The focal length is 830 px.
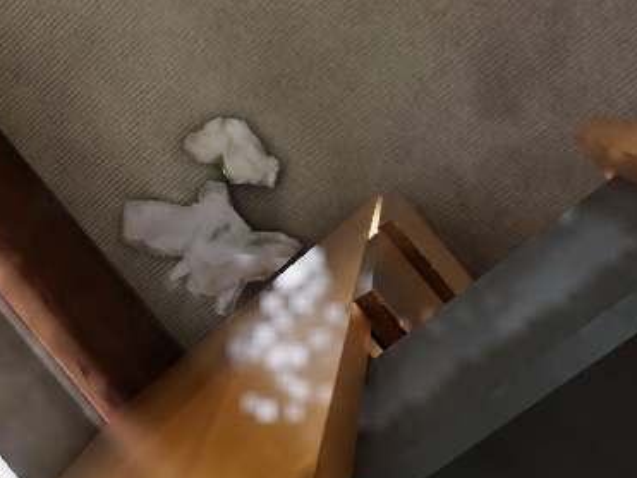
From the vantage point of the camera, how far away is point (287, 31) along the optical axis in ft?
3.235

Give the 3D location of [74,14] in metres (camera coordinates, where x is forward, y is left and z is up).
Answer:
(1.013, 0.299, 0.271)

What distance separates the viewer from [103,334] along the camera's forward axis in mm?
1095

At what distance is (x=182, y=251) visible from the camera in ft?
3.359

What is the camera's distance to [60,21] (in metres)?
1.016

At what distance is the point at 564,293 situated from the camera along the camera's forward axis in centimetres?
32.1

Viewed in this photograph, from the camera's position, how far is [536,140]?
0.975 metres

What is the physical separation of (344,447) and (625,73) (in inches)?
29.86

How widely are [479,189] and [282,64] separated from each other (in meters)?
0.275

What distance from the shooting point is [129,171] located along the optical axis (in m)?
1.040

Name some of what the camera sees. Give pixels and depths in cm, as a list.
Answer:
- smaller crumpled tissue [234, 145]: 99.6 cm
- larger crumpled tissue [188, 231]: 102.1 cm

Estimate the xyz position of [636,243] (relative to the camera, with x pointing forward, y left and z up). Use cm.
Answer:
(31.2, -11.5, -0.3)

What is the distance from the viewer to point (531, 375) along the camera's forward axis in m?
0.285
